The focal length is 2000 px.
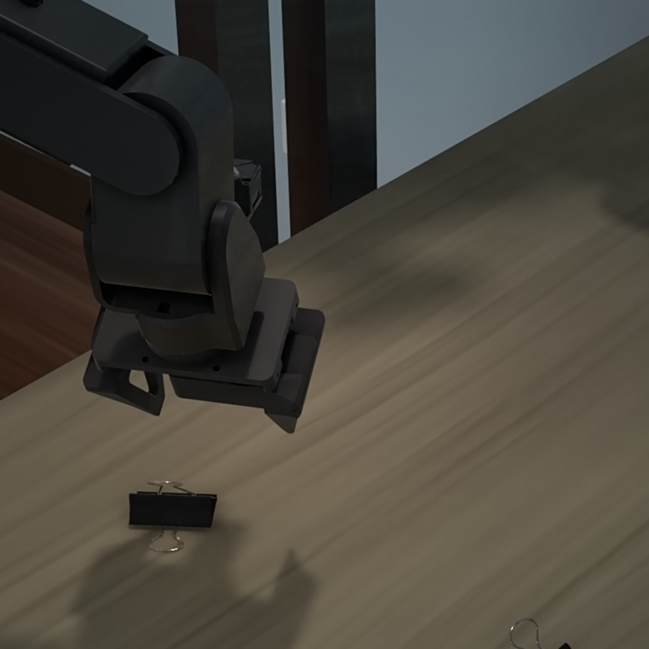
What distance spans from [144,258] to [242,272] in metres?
0.06

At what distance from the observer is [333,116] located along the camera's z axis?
1.61 m

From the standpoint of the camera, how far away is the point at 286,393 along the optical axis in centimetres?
107.1

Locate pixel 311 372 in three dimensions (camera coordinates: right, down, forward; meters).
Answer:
(-0.007, 0.026, 1.092)

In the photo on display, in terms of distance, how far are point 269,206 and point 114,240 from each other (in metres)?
0.64

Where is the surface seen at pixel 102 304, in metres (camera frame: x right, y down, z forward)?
(-0.115, -0.010, 1.037)

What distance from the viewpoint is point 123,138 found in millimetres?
958

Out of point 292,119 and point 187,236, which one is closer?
point 187,236

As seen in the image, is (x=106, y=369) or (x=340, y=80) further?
(x=340, y=80)

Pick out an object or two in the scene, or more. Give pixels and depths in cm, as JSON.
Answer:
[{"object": "black binder clip", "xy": [190, 505], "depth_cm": 120.4}]

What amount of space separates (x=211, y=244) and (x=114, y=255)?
0.05m

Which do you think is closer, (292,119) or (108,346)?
(108,346)

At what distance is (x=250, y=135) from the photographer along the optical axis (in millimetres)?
1581

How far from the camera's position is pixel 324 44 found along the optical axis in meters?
1.57

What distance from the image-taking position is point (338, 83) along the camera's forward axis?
1.60 m

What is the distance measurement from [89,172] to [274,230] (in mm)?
671

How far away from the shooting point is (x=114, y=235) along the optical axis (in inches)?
39.06

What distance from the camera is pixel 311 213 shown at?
1692mm
